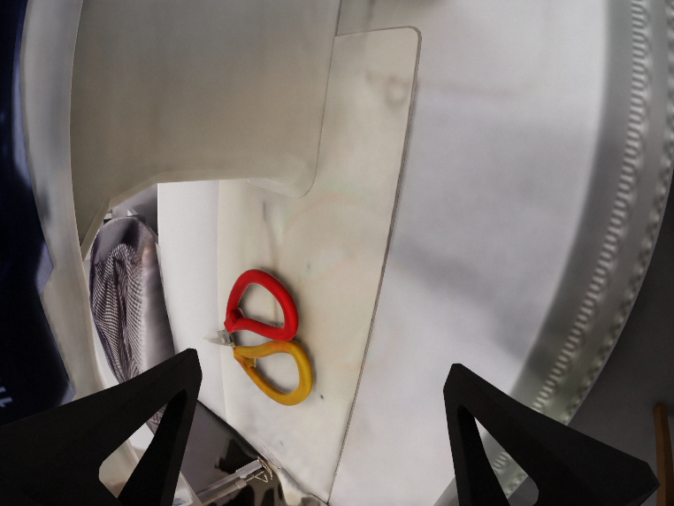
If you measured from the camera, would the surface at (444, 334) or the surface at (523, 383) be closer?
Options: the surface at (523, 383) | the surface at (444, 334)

the surface at (523, 383)

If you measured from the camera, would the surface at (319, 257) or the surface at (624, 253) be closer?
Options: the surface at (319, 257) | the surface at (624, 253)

the surface at (624, 253)

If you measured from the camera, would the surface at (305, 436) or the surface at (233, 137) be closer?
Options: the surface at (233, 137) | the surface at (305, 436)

the surface at (233, 137)

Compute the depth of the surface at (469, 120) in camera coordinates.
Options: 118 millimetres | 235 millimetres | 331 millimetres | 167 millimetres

118 millimetres

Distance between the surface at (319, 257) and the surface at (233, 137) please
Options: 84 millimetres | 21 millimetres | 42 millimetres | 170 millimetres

84 millimetres

